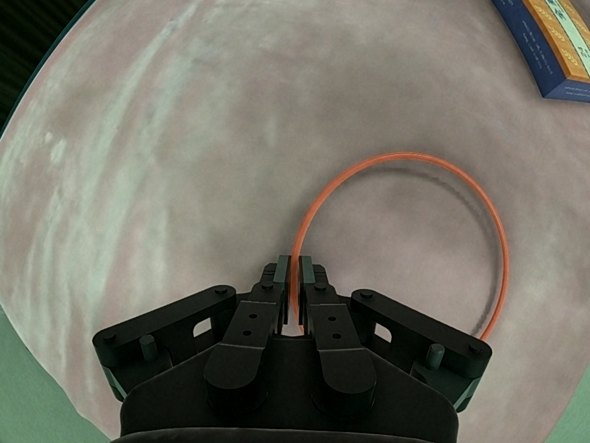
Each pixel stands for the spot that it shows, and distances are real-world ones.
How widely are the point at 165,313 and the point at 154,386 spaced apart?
0.04m

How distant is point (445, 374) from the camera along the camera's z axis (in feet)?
0.23

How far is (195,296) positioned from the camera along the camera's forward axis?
0.10 meters

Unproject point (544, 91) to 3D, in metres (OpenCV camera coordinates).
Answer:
(0.218, -0.113, 0.163)

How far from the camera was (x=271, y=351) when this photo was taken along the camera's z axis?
0.248ft

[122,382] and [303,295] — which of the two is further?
[303,295]

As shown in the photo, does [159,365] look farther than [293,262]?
No

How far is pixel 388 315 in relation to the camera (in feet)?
0.30

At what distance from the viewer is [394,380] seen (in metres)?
0.06

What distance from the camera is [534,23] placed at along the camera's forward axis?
0.467 feet

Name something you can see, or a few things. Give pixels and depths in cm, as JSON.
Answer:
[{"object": "orange ring", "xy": [309, 214], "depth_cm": 15.3}]

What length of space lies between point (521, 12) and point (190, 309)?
0.33 meters

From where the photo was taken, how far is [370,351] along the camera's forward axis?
77mm

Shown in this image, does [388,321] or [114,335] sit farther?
[388,321]

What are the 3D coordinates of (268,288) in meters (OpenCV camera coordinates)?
(-0.011, 0.027, 0.111)

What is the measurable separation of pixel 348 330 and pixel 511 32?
0.30 metres

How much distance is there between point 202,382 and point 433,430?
5.6cm

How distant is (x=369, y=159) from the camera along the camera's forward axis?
0.16 metres
